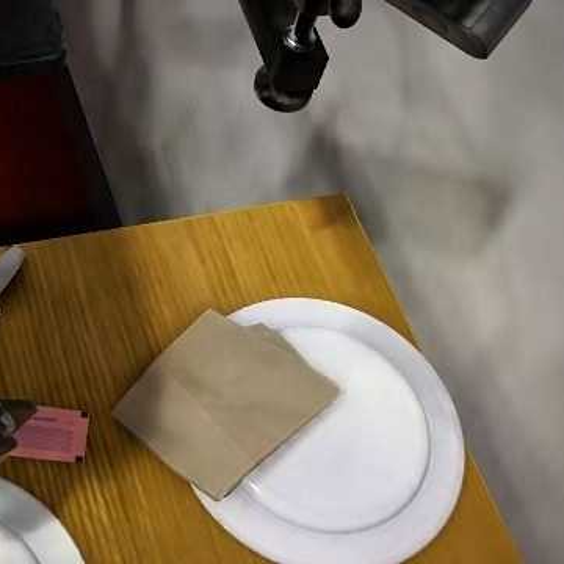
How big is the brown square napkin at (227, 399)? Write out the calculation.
Physical size ~ 9.3 cm
Endpoints: (169, 346), (279, 447)
Size in the image = sqrt((279 - 169)**2 + (447 - 346)**2) = 149 px
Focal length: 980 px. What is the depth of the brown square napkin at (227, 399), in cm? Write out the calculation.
Distance from the camera = focal length * physical size / size in the image = 980 * 9.3 / 149 = 61.2 cm
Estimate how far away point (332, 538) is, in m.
0.580
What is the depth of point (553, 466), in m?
0.612
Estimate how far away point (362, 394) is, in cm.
62.8
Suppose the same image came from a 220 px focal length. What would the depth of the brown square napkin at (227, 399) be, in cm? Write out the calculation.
Distance from the camera = focal length * physical size / size in the image = 220 * 9.3 / 149 = 13.7 cm
